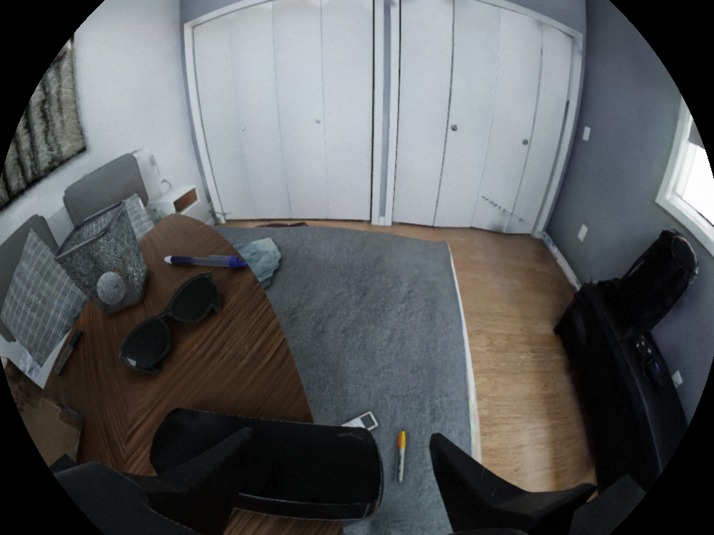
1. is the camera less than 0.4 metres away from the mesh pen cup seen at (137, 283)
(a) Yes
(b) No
(a)
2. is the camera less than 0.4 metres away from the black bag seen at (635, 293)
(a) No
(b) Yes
(a)
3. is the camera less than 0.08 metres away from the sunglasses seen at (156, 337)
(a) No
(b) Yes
(a)
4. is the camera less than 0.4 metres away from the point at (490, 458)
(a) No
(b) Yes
(a)
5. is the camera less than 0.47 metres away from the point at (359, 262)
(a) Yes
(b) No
(b)
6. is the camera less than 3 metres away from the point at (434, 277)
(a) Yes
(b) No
(a)
